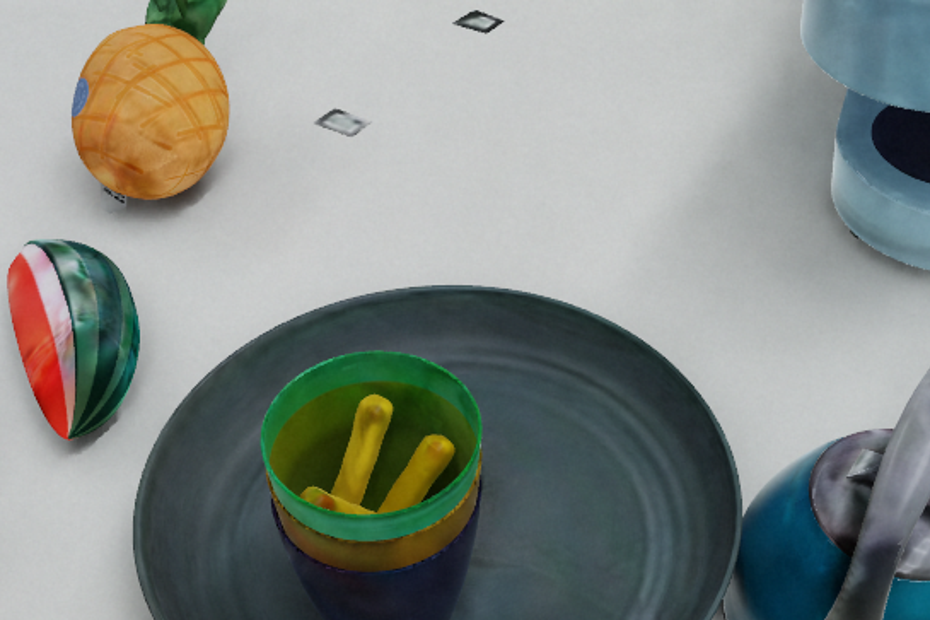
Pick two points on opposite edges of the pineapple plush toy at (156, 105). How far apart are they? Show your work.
Real span ≈ 8.1 cm
Edge pixels: (71, 108), (228, 103)
Apparent span = √((228 - 71)² + (108 - 103)²) = 157 px
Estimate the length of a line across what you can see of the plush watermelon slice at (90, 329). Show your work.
Real span ≈ 5.8 cm
Edge pixels: (18, 348), (138, 318)
Apparent span = √((138 - 18)² + (348 - 318)²) = 124 px
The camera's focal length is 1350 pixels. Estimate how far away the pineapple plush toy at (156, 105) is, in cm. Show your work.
Depth = focal length × real span / apparent span = 1350 × 8.1 / 157 = 69.6 cm
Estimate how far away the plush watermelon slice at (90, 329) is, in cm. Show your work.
Depth = focal length × real span / apparent span = 1350 × 5.8 / 124 = 63.1 cm
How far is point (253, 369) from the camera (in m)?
0.621
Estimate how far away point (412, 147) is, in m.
0.785
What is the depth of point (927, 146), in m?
0.717
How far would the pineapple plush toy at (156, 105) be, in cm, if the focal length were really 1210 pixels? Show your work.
Depth = focal length × real span / apparent span = 1210 × 8.1 / 157 = 62.4 cm
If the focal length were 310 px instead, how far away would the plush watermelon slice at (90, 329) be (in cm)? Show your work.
Depth = focal length × real span / apparent span = 310 × 5.8 / 124 = 14.5 cm
